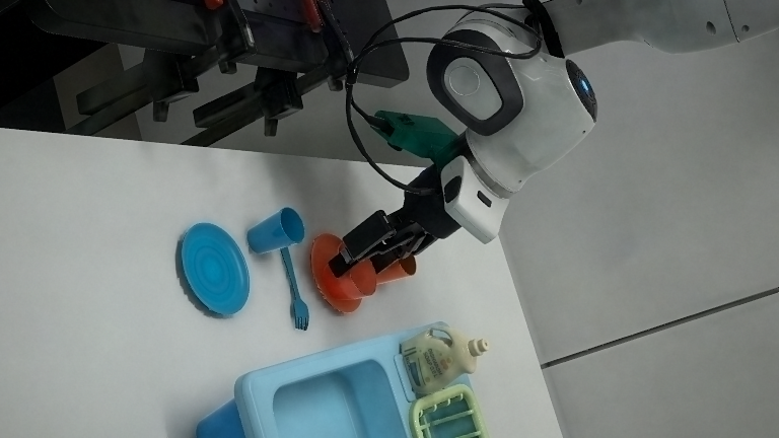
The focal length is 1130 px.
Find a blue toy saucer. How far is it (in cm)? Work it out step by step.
Position in the image: (215, 264)
Edges: (193, 225), (237, 312)
Size in the image = √((237 − 193)² + (312 − 225)²) = 97 px
Physical size ≈ 9.8 cm
Distance = focal length × physical size / size in the image = 1130 × 9.8 / 97 = 114.2 cm
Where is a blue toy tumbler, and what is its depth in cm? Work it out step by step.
Position in the image: (260, 236)
Edges: (250, 246), (302, 220)
Size in the image = √((302 − 250)² + (246 − 220)²) = 58 px
Physical size ≈ 6.3 cm
Distance = focal length × physical size / size in the image = 1130 × 6.3 / 58 = 122.7 cm
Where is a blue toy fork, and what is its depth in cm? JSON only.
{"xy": [299, 305], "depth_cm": 124.9}
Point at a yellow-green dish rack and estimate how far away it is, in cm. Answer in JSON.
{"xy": [425, 404], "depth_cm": 119.8}
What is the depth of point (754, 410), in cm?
154.1
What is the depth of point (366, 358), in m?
1.152
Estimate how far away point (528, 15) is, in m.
1.221
